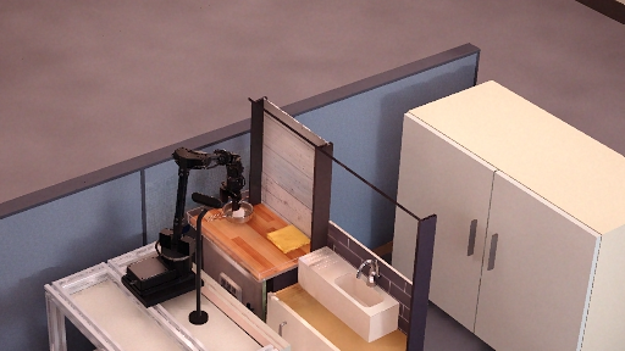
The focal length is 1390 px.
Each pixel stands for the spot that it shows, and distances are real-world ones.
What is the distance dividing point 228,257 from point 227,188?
8.63 inches

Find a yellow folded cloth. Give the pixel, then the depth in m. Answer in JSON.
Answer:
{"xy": [292, 240], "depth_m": 4.380}

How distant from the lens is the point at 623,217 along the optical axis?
4.240 m

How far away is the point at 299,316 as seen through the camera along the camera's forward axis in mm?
4199

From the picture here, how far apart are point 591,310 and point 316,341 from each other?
876 mm

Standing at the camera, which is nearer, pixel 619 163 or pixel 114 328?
pixel 114 328

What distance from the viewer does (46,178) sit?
5595 mm

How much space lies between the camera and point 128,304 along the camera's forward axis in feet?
13.676

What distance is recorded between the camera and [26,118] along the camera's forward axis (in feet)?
19.628

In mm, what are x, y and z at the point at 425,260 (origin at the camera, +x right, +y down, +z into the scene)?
(316, 238, 3903)

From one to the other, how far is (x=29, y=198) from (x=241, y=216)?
27.07 inches

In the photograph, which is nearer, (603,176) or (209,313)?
(209,313)

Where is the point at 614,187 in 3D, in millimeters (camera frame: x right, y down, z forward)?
(950, 36, 4383)

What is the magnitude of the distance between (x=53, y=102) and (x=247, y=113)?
853mm

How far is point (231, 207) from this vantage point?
178.10 inches

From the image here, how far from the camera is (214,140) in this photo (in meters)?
4.454

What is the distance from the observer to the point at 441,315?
4947mm

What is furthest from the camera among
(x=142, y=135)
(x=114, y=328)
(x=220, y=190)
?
(x=142, y=135)
